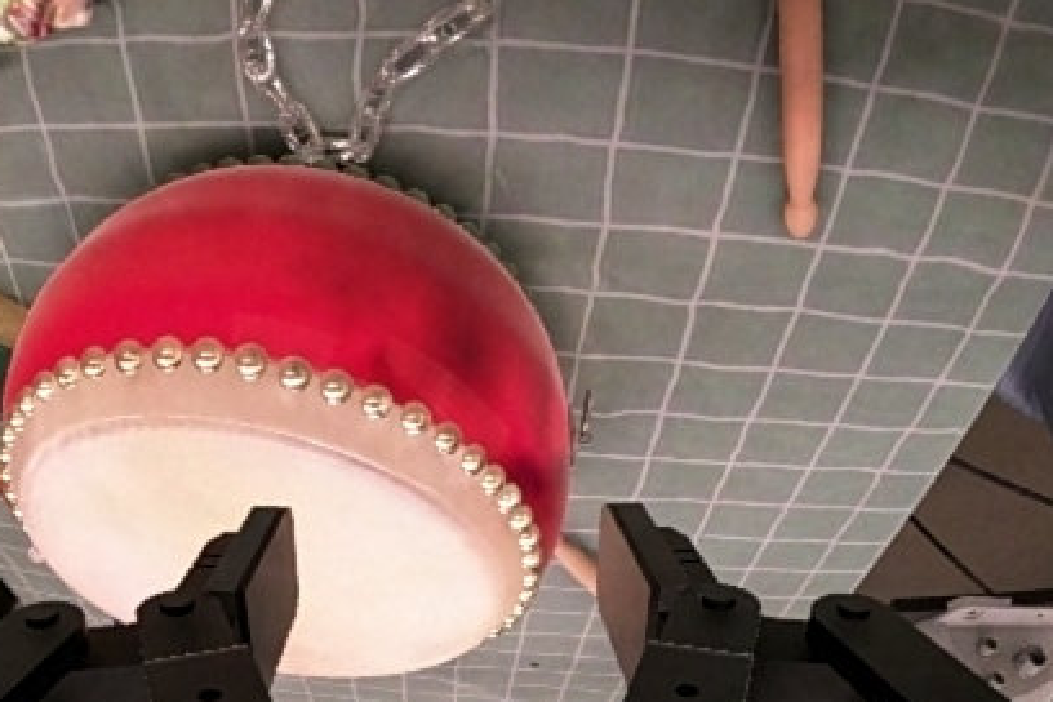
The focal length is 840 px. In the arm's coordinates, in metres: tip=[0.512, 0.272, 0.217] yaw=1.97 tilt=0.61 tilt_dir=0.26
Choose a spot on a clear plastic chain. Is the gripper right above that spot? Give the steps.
Clear plastic chain: pixel (429, 47)
Spot straight below the gripper: (495, 58)
Error right in the image: about -0.023 m
Error up in the image: about 0.007 m
Image right, in the arm's axes = (cos(yaw), sin(yaw)) = (cos(1.97), sin(1.97)) = (-0.389, 0.921)
Image up, in the arm's axes = (-sin(yaw), cos(yaw)) = (-0.921, -0.389)
Move = error right * image right + error up * image up = -0.023 * (-0.389, 0.921) + 0.007 * (-0.921, -0.389) = (0.002, -0.024) m
New position = tip + move = (0.512, 0.272) + (0.002, -0.024) = (0.514, 0.248) m
Distance to move = sqrt(0.002^2 + (-0.024)^2) = 0.024 m
Lined up (within 0.02 m)? 0.024 >= 0.02, so no
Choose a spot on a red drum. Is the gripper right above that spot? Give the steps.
Red drum: pixel (437, 455)
Spot straight below the gripper: (495, 58)
Error right in the image: about -0.011 m
Error up in the image: about -0.073 m
Image right, in the arm's axes = (cos(yaw), sin(yaw)) = (cos(1.97), sin(1.97)) = (-0.389, 0.921)
Image up, in the arm's axes = (-sin(yaw), cos(yaw)) = (-0.921, -0.389)
Move = error right * image right + error up * image up = -0.011 * (-0.389, 0.921) + (-0.073) * (-0.921, -0.389) = (0.072, 0.018) m
New position = tip + move = (0.512, 0.272) + (0.072, 0.018) = (0.584, 0.290) m
Distance to move = sqrt(0.072^2 + 0.018^2) = 0.074 m
Lined up (within 0.02 m)? 0.074 >= 0.02, so no
